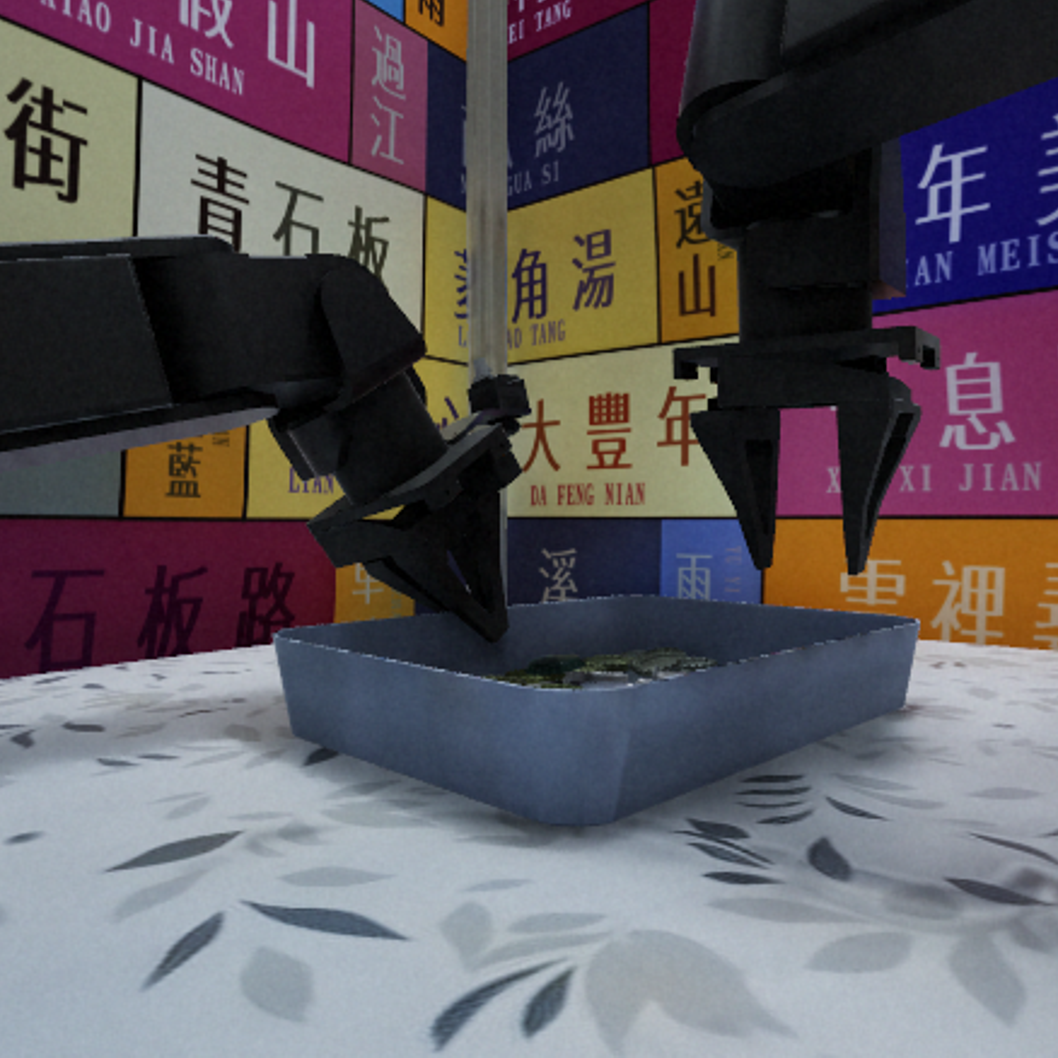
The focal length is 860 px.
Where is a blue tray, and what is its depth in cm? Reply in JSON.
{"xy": [783, 689], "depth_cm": 31.8}
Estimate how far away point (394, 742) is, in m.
0.297
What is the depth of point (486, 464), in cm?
41.7
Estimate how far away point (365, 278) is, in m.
0.397
